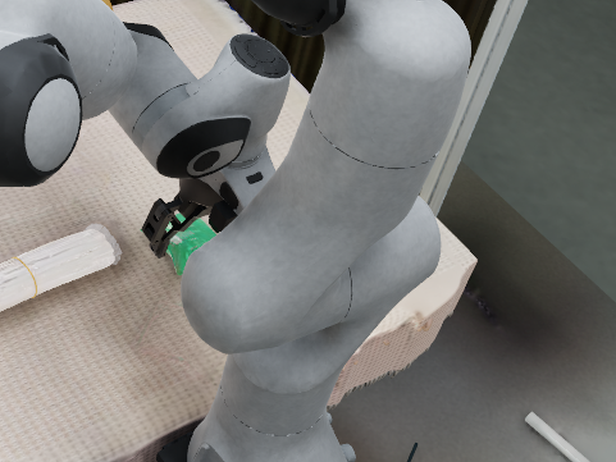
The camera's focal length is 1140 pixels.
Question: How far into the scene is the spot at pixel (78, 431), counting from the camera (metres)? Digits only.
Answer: 1.25

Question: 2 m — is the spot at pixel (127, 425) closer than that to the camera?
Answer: Yes.

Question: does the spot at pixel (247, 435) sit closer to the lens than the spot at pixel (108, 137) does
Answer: Yes.

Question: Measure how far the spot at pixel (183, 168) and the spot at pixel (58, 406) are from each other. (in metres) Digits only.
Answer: 0.31

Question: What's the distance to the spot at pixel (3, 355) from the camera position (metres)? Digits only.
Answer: 1.29

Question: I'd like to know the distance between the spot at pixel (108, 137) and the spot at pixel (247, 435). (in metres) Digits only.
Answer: 0.59

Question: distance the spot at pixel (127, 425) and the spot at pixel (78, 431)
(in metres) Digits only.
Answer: 0.05

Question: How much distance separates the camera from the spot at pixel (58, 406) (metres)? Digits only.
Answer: 1.27

